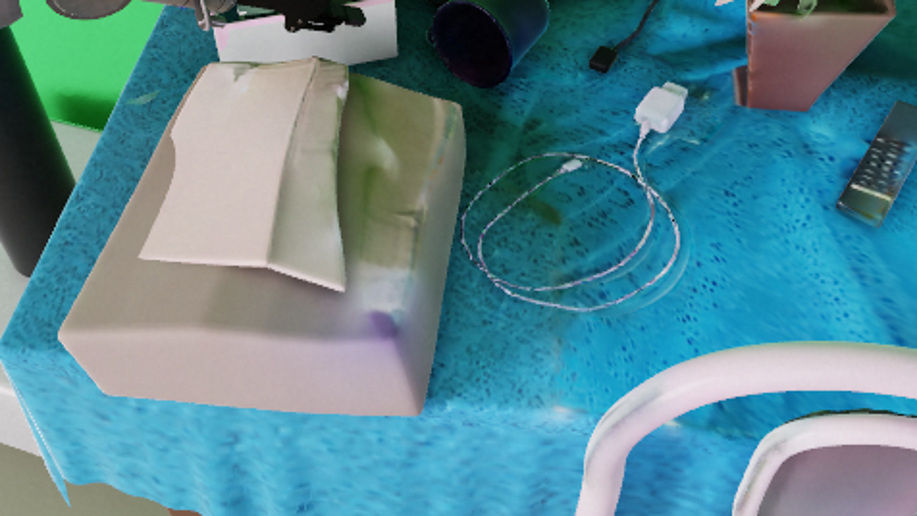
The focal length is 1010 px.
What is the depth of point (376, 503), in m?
0.92
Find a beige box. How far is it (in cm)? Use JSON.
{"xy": [268, 239], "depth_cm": 78.8}
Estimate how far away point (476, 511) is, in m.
0.92
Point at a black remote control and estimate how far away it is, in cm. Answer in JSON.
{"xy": [877, 164], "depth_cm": 95.1}
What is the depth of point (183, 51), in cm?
111.7
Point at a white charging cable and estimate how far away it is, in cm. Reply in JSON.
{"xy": [644, 129], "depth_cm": 99.6}
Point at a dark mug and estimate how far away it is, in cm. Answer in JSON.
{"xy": [496, 45], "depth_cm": 110.3}
